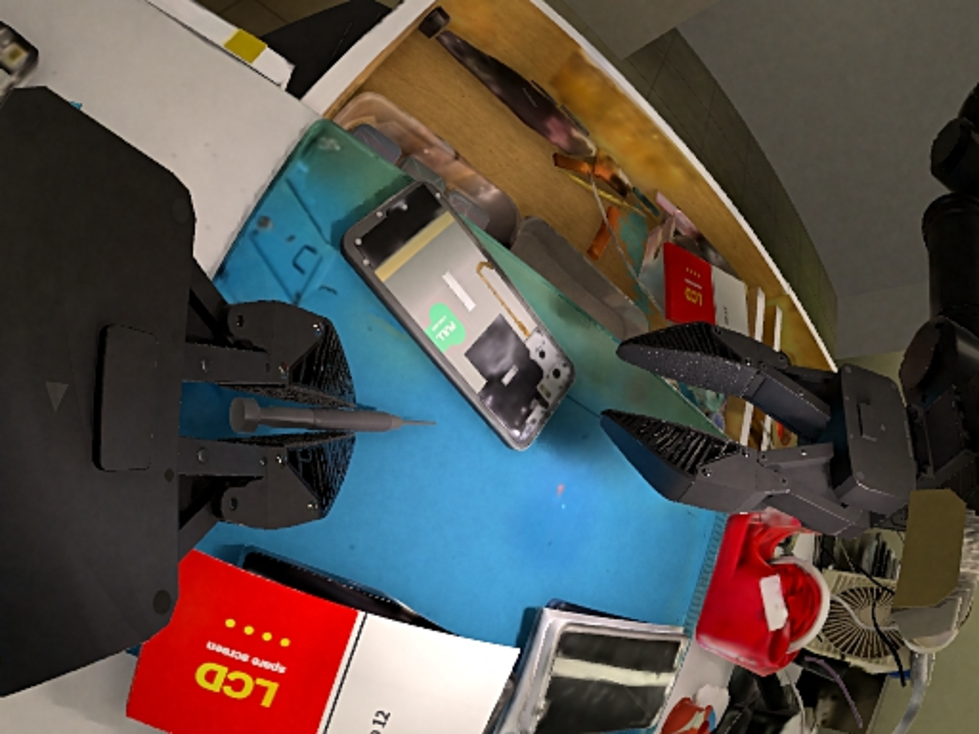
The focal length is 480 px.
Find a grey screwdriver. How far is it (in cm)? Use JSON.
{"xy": [343, 419], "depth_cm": 19.1}
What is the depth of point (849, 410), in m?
0.197
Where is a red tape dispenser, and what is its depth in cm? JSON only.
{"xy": [756, 591], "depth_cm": 34.8}
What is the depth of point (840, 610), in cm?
44.5
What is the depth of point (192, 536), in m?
0.091
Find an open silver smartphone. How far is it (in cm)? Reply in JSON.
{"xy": [486, 323], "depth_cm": 26.5}
